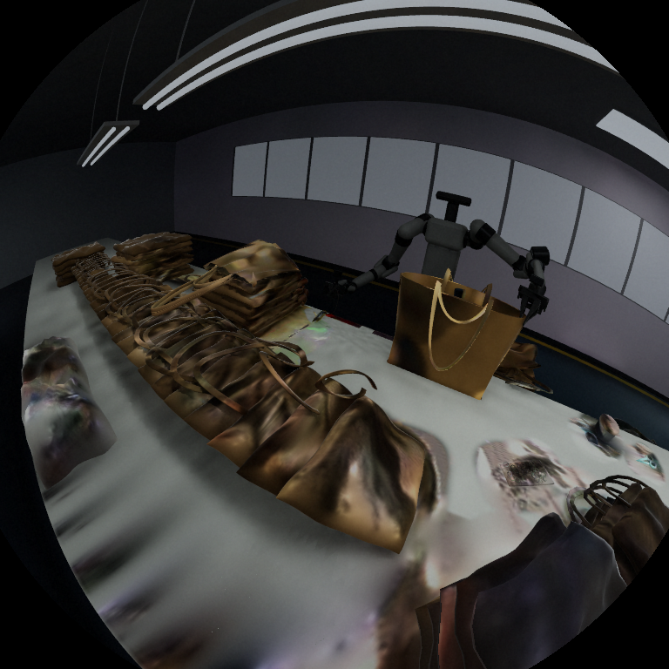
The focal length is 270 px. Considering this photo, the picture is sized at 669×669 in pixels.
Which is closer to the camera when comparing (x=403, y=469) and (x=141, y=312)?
(x=403, y=469)

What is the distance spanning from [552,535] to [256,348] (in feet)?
2.33

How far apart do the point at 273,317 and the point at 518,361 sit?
114.3 centimetres

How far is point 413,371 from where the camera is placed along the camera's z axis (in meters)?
0.84

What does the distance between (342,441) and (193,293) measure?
64.4 centimetres

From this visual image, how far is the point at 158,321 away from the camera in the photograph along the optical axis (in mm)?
694

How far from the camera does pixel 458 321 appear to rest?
64.6 cm

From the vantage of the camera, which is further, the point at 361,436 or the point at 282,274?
the point at 282,274

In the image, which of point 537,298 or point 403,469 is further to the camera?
point 537,298

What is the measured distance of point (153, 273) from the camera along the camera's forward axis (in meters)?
1.18

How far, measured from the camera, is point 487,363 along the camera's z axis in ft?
2.29

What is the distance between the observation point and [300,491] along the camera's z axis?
328 mm

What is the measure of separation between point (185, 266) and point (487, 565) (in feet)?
5.77

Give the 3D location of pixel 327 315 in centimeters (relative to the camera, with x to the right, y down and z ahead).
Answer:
(-2.8, -8.0, 113.8)

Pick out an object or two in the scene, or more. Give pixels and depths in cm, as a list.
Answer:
- tan bag [472, 332]: 68.4 cm

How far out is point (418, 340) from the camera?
787 mm

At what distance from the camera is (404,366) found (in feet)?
2.79

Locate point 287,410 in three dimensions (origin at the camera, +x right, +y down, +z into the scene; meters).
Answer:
(-0.090, 0.144, 0.485)
